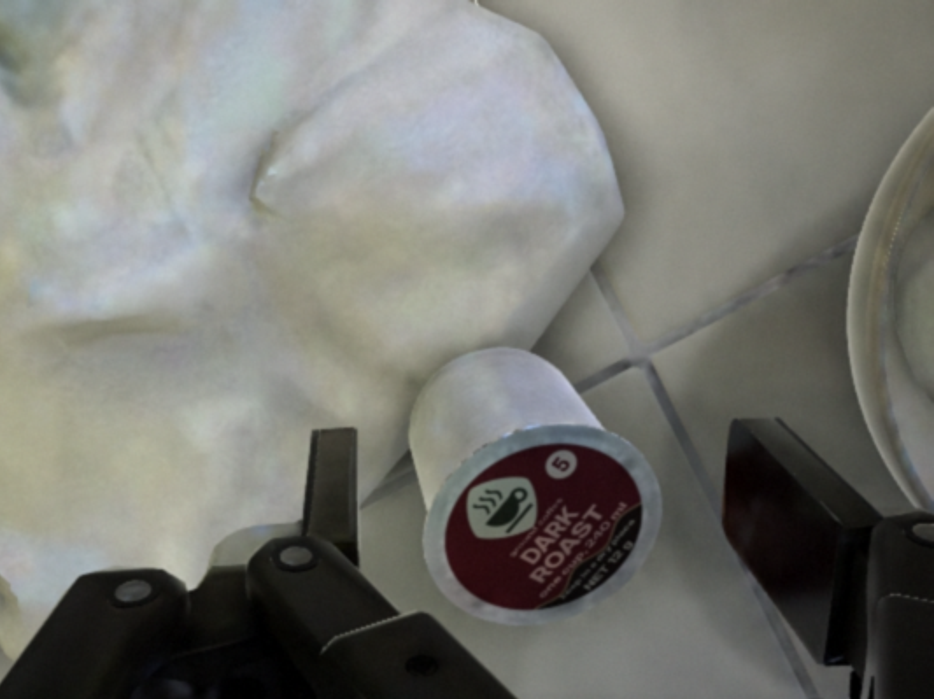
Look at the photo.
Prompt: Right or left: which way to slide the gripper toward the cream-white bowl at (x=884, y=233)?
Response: right

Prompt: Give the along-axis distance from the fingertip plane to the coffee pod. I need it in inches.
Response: 0.9

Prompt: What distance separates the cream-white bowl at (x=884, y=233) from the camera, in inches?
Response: 7.1

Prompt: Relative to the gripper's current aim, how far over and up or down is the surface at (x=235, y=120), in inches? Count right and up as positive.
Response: [-2.2, 1.9]

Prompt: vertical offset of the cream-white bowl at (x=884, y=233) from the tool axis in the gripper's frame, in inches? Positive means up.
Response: 1.3

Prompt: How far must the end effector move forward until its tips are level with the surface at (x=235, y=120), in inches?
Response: 3.0

